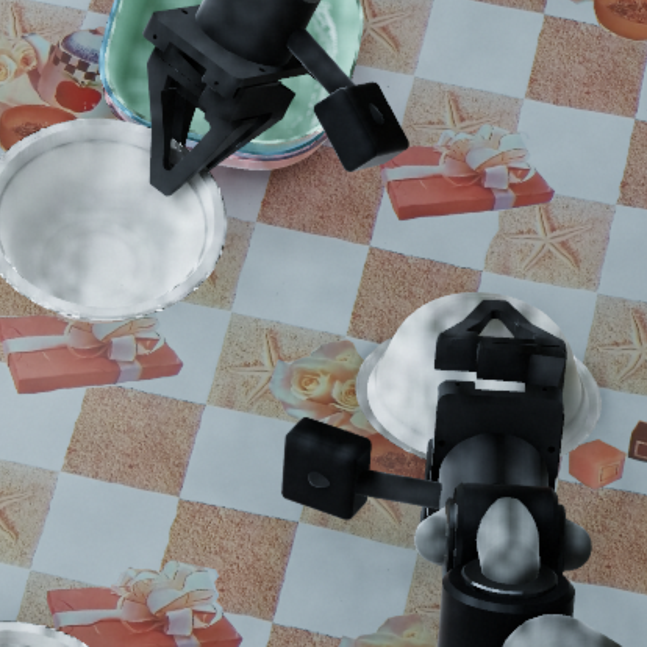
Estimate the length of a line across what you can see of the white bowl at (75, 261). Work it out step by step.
True size ≈ 13.5 cm
Edges: (3, 154), (196, 287)
Apparent size = √((196 − 3)² + (287 − 154)²) = 234 px
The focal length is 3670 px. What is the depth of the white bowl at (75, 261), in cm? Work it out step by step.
Distance from the camera = focal length × true size / apparent size = 3670 × 13.5 / 234 = 211.7 cm
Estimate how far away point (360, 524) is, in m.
2.018
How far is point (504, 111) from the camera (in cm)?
219.1
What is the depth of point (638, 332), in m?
2.101
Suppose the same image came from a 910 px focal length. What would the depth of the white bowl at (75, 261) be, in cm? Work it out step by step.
Distance from the camera = focal length × true size / apparent size = 910 × 13.5 / 234 = 52.5 cm
